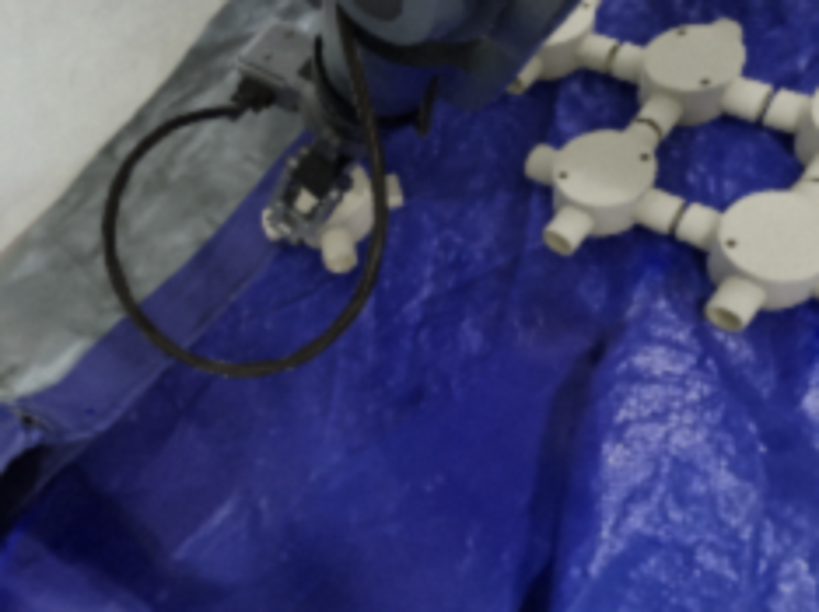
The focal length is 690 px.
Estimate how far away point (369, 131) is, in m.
0.26
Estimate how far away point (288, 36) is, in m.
0.40
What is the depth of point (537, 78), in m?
0.57
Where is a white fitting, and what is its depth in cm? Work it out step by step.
Location: (750, 271)
Edge pixels: (764, 192), (787, 307)
Apparent size = sqrt((787 - 764)^2 + (307 - 192)^2) = 117 px
Real size ≈ 7.2 cm
Distance from the camera = focal length * real size / apparent size = 690 * 7.2 / 117 = 42.5 cm
